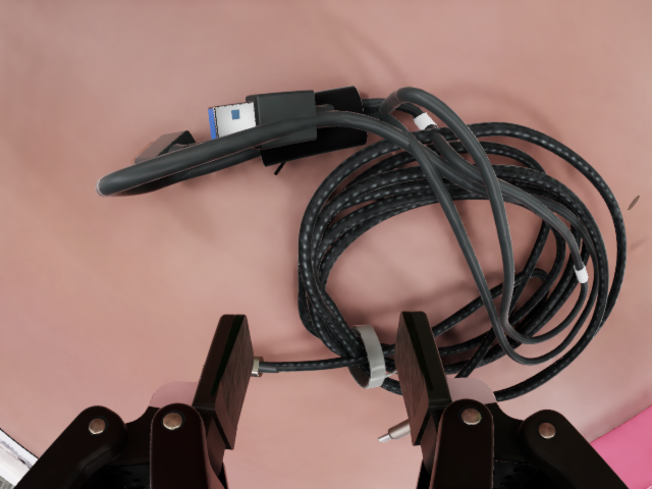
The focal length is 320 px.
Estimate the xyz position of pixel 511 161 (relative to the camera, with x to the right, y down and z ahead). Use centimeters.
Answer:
(7.9, -3.5, 11.9)

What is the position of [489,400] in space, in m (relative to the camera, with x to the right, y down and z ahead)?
(0.040, 0.039, 0.067)

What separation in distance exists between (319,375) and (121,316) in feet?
0.37

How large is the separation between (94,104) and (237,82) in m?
0.07

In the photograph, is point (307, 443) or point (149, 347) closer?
point (149, 347)

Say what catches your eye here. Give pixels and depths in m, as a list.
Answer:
- black cable (276,132): 0.083 m

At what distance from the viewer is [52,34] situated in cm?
8.6

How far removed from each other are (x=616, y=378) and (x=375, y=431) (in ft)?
0.78

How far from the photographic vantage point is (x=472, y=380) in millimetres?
73

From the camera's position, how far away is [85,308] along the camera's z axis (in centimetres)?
14.7

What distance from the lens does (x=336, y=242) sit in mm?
126

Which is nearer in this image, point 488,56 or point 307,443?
point 488,56

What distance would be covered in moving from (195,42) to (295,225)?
0.272 feet

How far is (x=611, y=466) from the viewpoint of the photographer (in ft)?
0.68

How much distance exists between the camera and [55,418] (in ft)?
0.68

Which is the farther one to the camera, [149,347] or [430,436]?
[149,347]

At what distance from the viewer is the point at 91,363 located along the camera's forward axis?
0.546 feet

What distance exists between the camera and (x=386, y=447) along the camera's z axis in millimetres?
204
